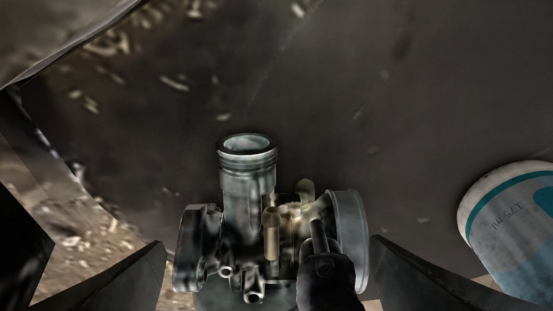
| camera range to the spot at pixel (136, 303) | 12 centimeters |
| 3D distance between the spot at pixel (169, 257) and the spot at pixel (288, 138) | 10 centimeters |
| the spot at pixel (352, 24) distance from viewpoint | 13 centimeters |
| the spot at pixel (169, 257) depth (from camera) | 19 centimeters |
| the spot at pixel (77, 46) or the spot at pixel (26, 231) nearer camera | the spot at pixel (26, 231) |
| depth reading for the spot at pixel (406, 85) | 14 centimeters |
